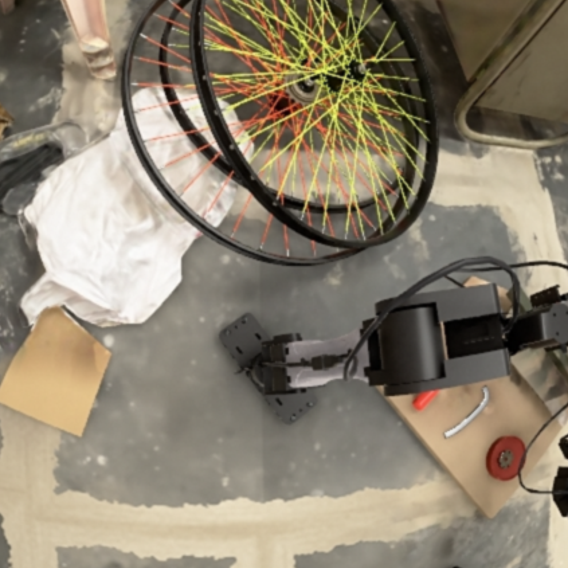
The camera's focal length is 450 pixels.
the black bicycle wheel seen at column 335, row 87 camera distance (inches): 27.8
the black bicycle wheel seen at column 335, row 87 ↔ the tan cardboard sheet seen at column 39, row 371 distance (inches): 28.1
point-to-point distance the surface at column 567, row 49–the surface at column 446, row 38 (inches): 20.7
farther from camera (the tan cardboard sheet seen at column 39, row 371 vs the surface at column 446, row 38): surface at column 446, row 38
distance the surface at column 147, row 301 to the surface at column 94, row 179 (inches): 8.7
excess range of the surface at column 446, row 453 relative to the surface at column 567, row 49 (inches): 6.5
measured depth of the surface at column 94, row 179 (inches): 26.7
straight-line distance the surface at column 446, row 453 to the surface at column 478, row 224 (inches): 19.2
